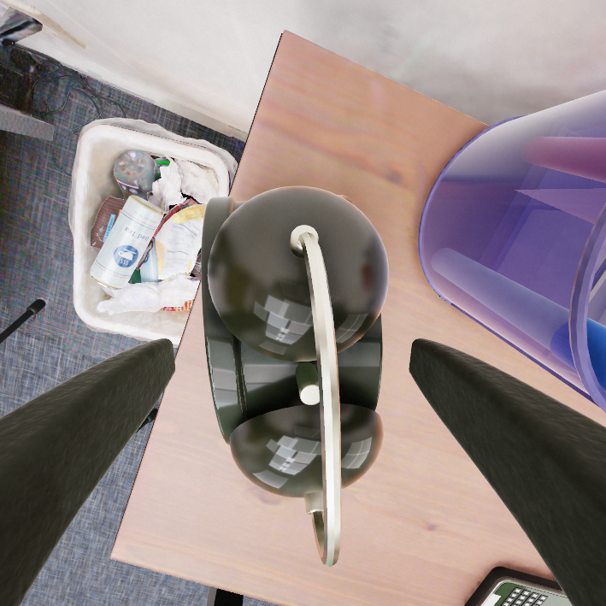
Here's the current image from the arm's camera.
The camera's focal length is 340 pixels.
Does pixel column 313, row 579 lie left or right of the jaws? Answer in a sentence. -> Horizontally, pixel column 313, row 579 is offset from the gripper to the right.
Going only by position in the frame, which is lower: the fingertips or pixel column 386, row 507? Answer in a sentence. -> In the frame, pixel column 386, row 507 appears lower than the fingertips.
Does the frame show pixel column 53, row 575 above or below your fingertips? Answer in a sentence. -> In the frame, pixel column 53, row 575 is below the fingertips.
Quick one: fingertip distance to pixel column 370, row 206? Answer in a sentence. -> The gap between the jaw tips and pixel column 370, row 206 is about 10.1 cm.
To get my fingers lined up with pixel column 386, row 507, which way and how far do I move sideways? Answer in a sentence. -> The lateral shift required before the jaws line up with pixel column 386, row 507 is 6.7 cm right.
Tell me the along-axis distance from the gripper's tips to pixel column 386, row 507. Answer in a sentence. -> The gripper's remaining advance to be level with pixel column 386, row 507 is 8.3 cm.
